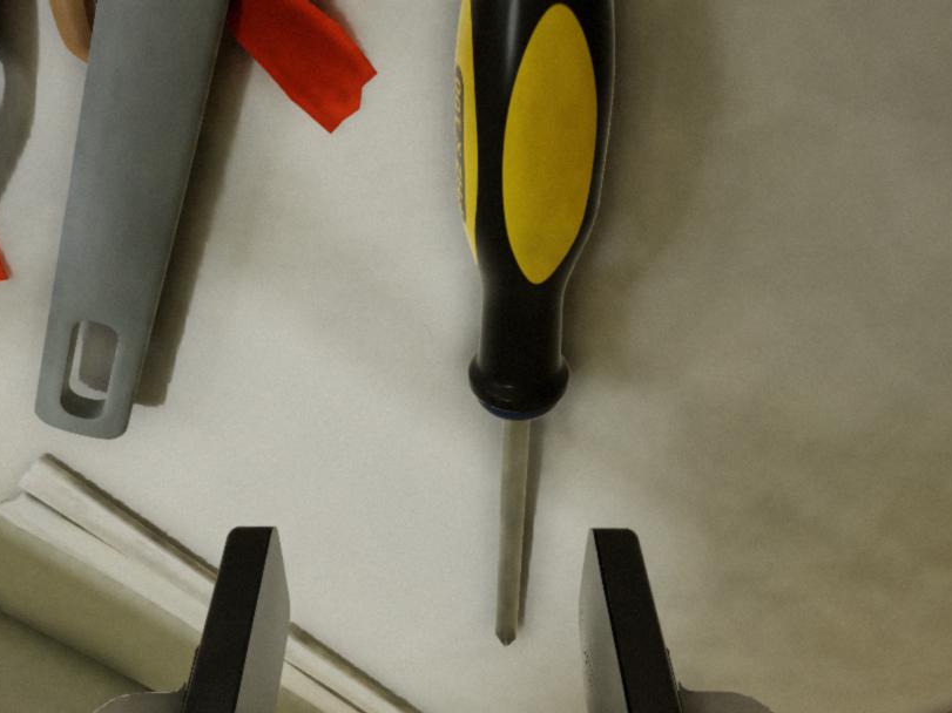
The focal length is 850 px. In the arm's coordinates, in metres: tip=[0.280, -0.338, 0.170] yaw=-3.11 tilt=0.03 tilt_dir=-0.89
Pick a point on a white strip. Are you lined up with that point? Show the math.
White strip: at (188, 581)
Where the gripper would land: (443, 301)
Gap right in the image ≈ -0.075 m
Gap up in the image ≈ -0.093 m
Image right, in the arm's axes = (cos(yaw), sin(yaw)) = (cos(-3.11), sin(-3.11)) = (-1.000, -0.032)
Image up, in the arm's axes = (-sin(yaw), cos(yaw)) = (0.032, -1.000)
Move = gap right × image right + gap up × image up = -0.075 × (-1.000, -0.032) + (-0.093) × (0.032, -1.000) = (0.072, 0.095) m
Goal = tip + move = (0.280, -0.338) + (0.072, 0.095) = (0.352, -0.243) m
Distance to move = √(0.072² + 0.095²) = 0.119 m
Lined up (within 0.02 m)? 0.119 ≥ 0.02, so no
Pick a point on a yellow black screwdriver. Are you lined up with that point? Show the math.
Yellow black screwdriver: at (551, 59)
Where the gripper would land: (443, 301)
Gap right in the image ≈ 0.018 m
Gap up in the image ≈ 0.059 m
Image right, in the arm's axes = (cos(yaw), sin(yaw)) = (cos(-3.11), sin(-3.11)) = (-1.000, -0.032)
Image up, in the arm's axes = (-sin(yaw), cos(yaw)) = (0.032, -1.000)
Move = gap right × image right + gap up × image up = 0.018 × (-1.000, -0.032) + 0.059 × (0.032, -1.000) = (-0.016, -0.060) m
Goal = tip + move = (0.280, -0.338) + (-0.016, -0.060) = (0.264, -0.398) m
Distance to move = √((-0.016)² + (-0.060)²) = 0.062 m
Lined up (within 0.02 m)? 0.062 ≥ 0.02, so no
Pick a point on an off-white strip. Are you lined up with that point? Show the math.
Off-white strip: at (65, 532)
Where the gripper would land: (443, 301)
Gap right in the image ≈ -0.107 m
Gap up in the image ≈ -0.074 m
Image right, in the arm's axes = (cos(yaw), sin(yaw)) = (cos(-3.11), sin(-3.11)) = (-1.000, -0.032)
Image up, in the arm's axes = (-sin(yaw), cos(yaw)) = (0.032, -1.000)
Move = gap right × image right + gap up × image up = -0.107 × (-1.000, -0.032) + (-0.074) × (0.032, -1.000) = (0.105, 0.077) m
Goal = tip + move = (0.280, -0.338) + (0.105, 0.077) = (0.385, -0.261) m
Distance to move = √(0.105² + 0.077²) = 0.130 m
Lined up (within 0.02 m)? 0.130 ≥ 0.02, so no
